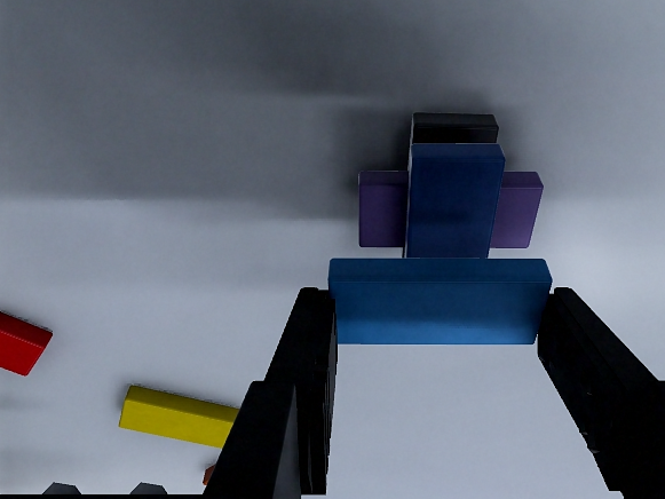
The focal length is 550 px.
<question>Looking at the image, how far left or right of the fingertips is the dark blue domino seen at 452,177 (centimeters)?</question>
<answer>right: 0.4</answer>
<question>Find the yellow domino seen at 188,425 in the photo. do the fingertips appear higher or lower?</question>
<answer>higher</answer>
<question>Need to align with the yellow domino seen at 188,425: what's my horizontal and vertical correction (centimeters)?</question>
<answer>left: 8.0 / down: 8.0</answer>
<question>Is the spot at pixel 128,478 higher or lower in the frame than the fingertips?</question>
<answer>lower</answer>
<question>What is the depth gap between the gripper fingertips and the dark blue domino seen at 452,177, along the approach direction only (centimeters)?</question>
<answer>1.3</answer>
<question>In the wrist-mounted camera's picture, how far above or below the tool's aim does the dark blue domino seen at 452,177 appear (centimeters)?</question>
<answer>up: 2.8</answer>
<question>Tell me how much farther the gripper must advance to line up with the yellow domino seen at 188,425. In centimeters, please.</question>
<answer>6.5</answer>
